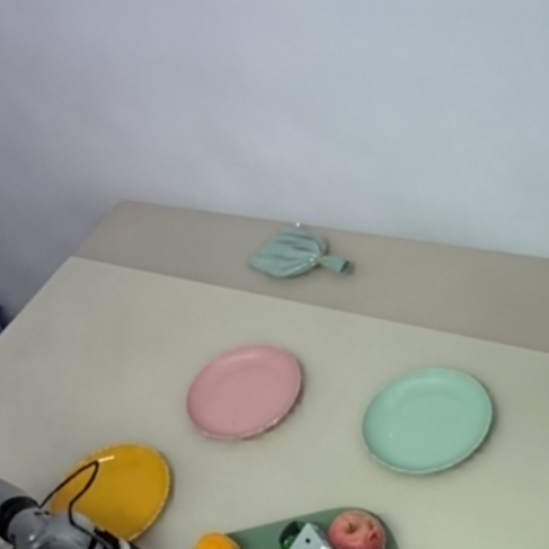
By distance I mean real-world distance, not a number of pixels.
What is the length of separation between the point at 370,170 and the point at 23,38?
0.699m

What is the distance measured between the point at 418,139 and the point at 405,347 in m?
0.324

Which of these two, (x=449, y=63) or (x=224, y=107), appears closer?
(x=449, y=63)

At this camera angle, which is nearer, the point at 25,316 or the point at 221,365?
the point at 221,365

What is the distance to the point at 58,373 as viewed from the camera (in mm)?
1943

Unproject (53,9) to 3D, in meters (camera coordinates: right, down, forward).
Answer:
(-0.382, -0.457, 1.957)

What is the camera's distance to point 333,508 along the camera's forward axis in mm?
1549

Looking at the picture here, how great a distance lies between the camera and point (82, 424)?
183.2cm

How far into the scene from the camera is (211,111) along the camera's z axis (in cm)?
194.3

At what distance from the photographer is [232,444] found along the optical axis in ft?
5.574

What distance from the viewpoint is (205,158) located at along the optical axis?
2046 mm

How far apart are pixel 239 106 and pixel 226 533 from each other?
72.8 centimetres

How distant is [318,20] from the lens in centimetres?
167.3

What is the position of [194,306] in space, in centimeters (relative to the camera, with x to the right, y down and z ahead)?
(-14.1, 5.5, 196.1)

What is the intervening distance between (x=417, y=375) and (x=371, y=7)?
53.7cm

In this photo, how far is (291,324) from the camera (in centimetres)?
185.3

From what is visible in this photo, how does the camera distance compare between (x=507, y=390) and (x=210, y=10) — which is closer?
(x=507, y=390)

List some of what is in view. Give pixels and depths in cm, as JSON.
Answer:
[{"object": "pink plate", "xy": [231, 398], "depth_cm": 176.3}, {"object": "light green plate", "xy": [424, 422], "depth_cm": 161.0}, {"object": "tied bag", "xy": [293, 254], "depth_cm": 193.2}]
